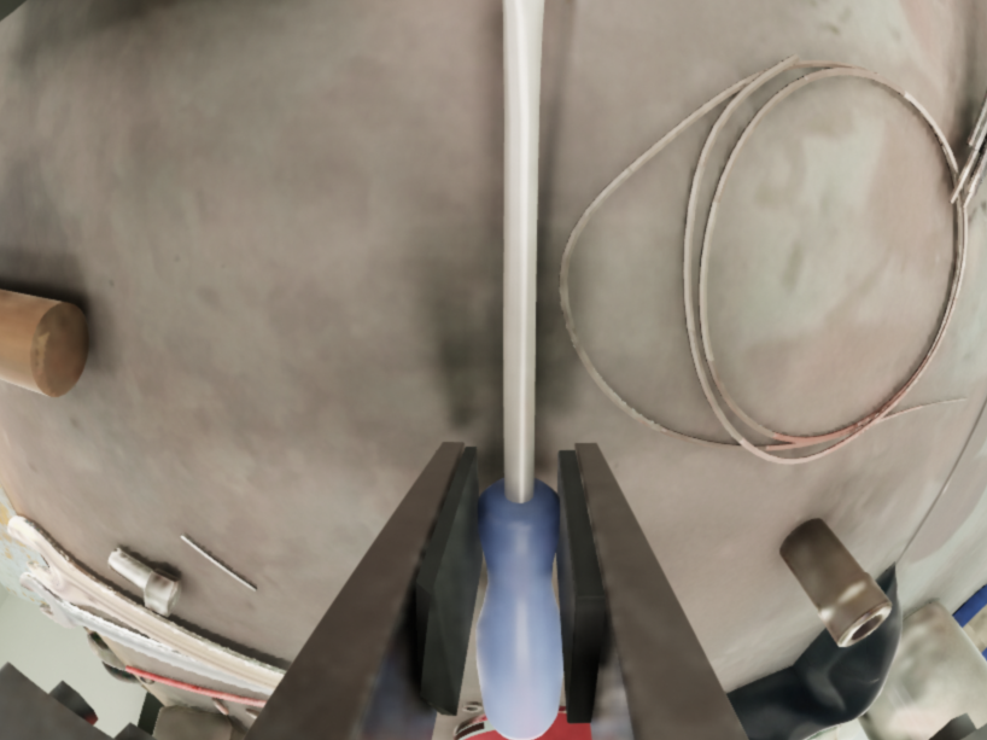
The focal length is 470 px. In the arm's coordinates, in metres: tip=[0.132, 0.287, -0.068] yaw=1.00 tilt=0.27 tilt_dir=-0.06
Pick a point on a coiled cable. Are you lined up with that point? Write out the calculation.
Coiled cable: at (841, 69)
Going straight down, the gripper lands at: (508, 433)
Gap right in the picture ≈ 0.073 m
Gap up in the picture ≈ 0.088 m
Picture right, in the arm's axes = (cos(yaw), sin(yaw)) = (cos(1.00), sin(1.00)) = (0.540, 0.841)
Picture up, in the arm's axes = (-sin(yaw), cos(yaw)) = (-0.841, 0.540)
Move = gap right × picture right + gap up × picture up = 0.073 × (0.540, 0.841) + 0.088 × (-0.841, 0.540) = (-0.035, 0.109) m
New position = tip + move = (0.132, 0.287) + (-0.035, 0.109) = (0.097, 0.396) m
Distance to move = √((-0.035)² + 0.109²) = 0.114 m
Lined up (within 0.02 m)? 0.114 ≥ 0.02, so no
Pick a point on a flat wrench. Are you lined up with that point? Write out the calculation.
Flat wrench: at (60, 584)
Going straight down, the gripper lands at: (508, 433)
Gap right in the picture ≈ -0.197 m
Gap up in the picture ≈ -0.072 m
Picture right, in the arm's axes = (cos(yaw), sin(yaw)) = (cos(1.00), sin(1.00)) = (0.540, 0.841)
Picture up, in the arm's axes = (-sin(yaw), cos(yaw)) = (-0.841, 0.540)
Move = gap right × picture right + gap up × picture up = -0.197 × (0.540, 0.841) + (-0.072) × (-0.841, 0.540) = (-0.046, -0.205) m
New position = tip + move = (0.132, 0.287) + (-0.046, -0.205) = (0.086, 0.082) m
Distance to move = √((-0.046)² + (-0.205)²) = 0.210 m
Lined up (within 0.02 m)? 0.210 ≥ 0.02, so no
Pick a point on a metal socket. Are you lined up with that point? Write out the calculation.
Metal socket: at (845, 619)
Going straight down, the gripper lands at: (508, 433)
Gap right in the picture ≈ 0.094 m
Gap up in the picture ≈ -0.055 m
Picture right, in the arm's axes = (cos(yaw), sin(yaw)) = (cos(1.00), sin(1.00)) = (0.540, 0.841)
Picture up, in the arm's axes = (-sin(yaw), cos(yaw)) = (-0.841, 0.540)
Move = gap right × picture right + gap up × picture up = 0.094 × (0.540, 0.841) + (-0.055) × (-0.841, 0.540) = (0.097, 0.049) m
New position = tip + move = (0.132, 0.287) + (0.097, 0.049) = (0.229, 0.336) m
Distance to move = √(0.097² + 0.049²) = 0.109 m
Lined up (within 0.02 m)? 0.109 ≥ 0.02, so no
